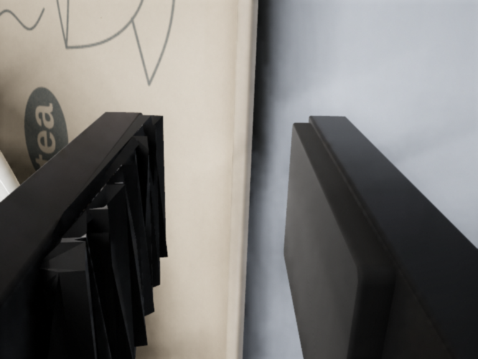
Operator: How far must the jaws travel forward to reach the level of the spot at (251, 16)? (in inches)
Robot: 1.0
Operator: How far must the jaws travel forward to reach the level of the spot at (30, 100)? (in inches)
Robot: 3.2
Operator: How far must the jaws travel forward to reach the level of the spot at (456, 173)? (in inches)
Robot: 0.4
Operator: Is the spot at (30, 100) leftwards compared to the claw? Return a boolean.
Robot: true
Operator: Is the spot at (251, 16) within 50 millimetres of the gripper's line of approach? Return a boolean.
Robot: true
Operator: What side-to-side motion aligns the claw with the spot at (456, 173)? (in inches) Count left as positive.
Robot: -1.9
